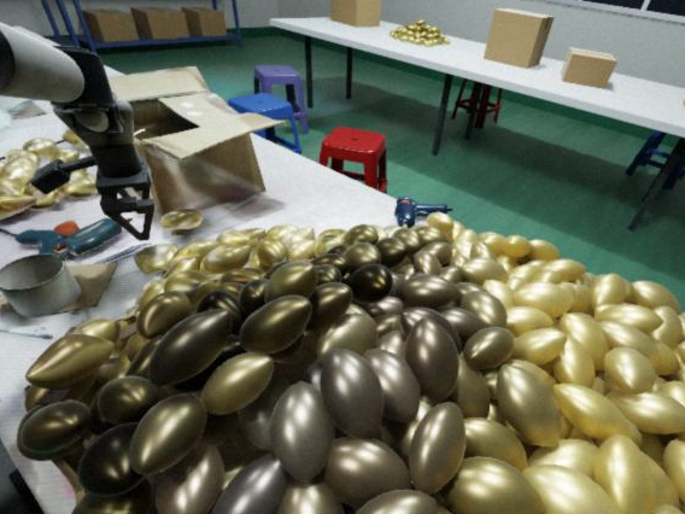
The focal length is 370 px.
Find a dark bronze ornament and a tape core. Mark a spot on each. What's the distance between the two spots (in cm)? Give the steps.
Dark bronze ornament: at (195, 339), depth ≈ 30.1 cm
Tape core: at (42, 272), depth ≈ 62.1 cm
Offset in the image plane ≈ 43.1 cm
Depth offset = 62.1 − 30.1 = 32.0 cm
Distance = √(offset in the image plane² + depth offset²) = √(43.1² + 32.0²) = 53.7 cm
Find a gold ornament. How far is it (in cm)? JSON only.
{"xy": [227, 258], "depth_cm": 52.8}
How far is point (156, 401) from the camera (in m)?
0.34
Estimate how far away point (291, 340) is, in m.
0.33
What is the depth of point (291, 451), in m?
0.29
